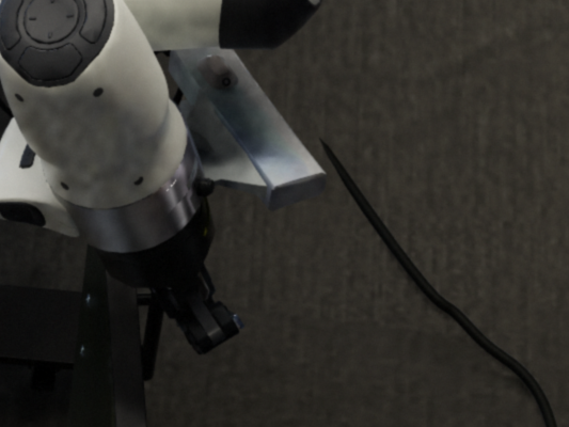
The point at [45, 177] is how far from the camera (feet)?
approx. 5.0ft

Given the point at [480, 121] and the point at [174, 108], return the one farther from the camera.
the point at [480, 121]

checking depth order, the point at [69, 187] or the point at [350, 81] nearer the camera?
the point at [69, 187]

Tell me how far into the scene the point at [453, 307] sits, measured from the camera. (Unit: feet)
approx. 8.7ft

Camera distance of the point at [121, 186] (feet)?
approx. 4.9ft

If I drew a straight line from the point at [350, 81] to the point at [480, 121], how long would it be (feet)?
approx. 0.5ft

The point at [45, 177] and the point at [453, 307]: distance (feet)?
approx. 3.8ft

